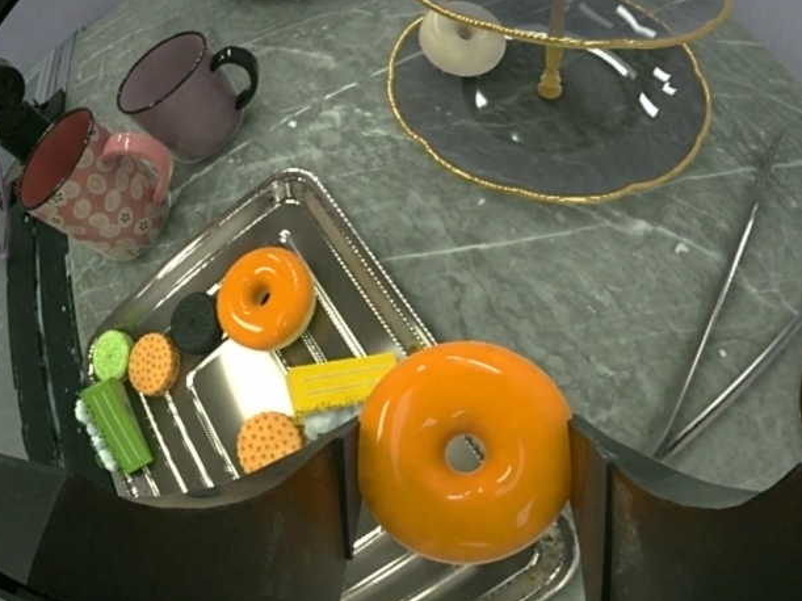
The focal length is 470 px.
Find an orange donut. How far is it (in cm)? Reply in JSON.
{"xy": [477, 532], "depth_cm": 12.7}
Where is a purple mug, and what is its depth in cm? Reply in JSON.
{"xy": [164, 104], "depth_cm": 26.0}
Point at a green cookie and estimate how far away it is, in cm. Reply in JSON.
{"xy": [109, 352], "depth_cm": 28.7}
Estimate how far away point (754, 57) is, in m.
0.33
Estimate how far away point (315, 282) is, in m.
0.30
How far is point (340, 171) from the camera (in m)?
0.32
